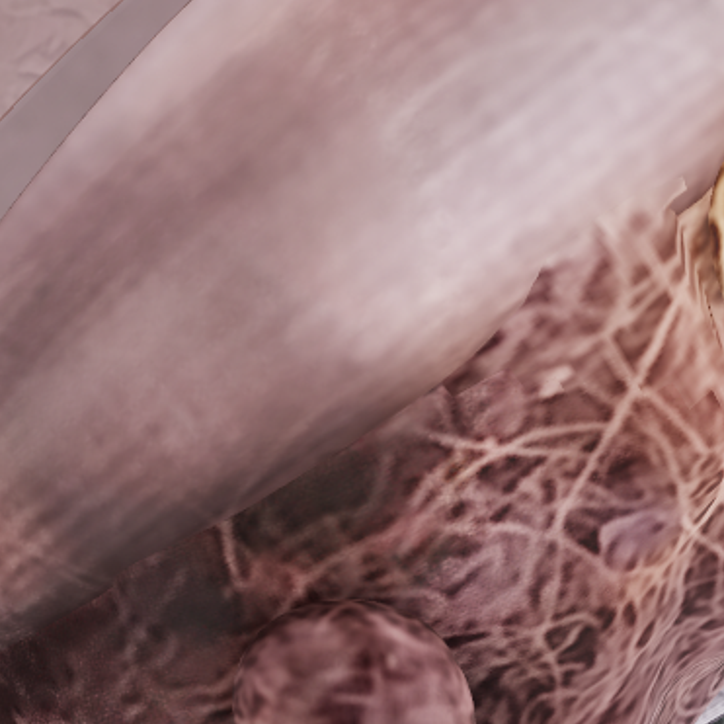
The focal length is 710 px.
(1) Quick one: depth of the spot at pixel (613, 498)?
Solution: 11.9 centimeters
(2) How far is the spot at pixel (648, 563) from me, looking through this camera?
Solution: 12.6 centimeters
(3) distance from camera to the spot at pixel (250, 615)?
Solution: 12.4 centimeters
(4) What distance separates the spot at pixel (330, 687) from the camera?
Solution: 10.8 centimeters
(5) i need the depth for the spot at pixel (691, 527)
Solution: 12.7 centimeters
